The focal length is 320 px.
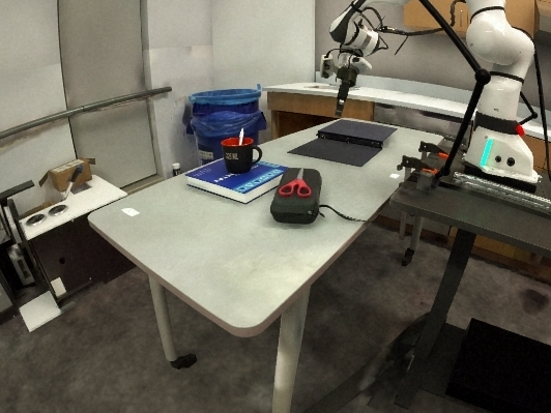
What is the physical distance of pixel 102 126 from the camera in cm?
203.5

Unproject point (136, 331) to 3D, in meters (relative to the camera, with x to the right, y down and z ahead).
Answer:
(-0.665, 0.586, 1.316)

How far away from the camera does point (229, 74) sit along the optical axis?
8.572ft

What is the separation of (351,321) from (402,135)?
3.068 ft

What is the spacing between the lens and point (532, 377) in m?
0.760

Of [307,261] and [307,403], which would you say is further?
[307,403]

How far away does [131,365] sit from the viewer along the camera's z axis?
3.732ft

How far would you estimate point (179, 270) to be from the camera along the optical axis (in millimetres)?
549

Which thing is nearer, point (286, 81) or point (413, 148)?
point (413, 148)

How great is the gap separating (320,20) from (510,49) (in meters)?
2.294

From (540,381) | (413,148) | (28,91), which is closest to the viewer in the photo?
(540,381)

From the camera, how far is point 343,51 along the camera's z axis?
3.436 feet

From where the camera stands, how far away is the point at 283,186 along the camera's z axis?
28.03 inches

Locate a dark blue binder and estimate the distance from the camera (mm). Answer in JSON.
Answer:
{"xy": [339, 144], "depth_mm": 1254}

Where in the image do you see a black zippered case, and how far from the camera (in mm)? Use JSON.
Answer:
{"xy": [295, 208], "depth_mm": 664}

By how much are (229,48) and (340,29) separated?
6.135 feet

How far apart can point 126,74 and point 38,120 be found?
79.1 centimetres

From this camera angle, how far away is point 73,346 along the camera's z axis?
1.193 m

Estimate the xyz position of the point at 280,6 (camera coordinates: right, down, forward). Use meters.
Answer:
(0.025, -1.734, 2.366)
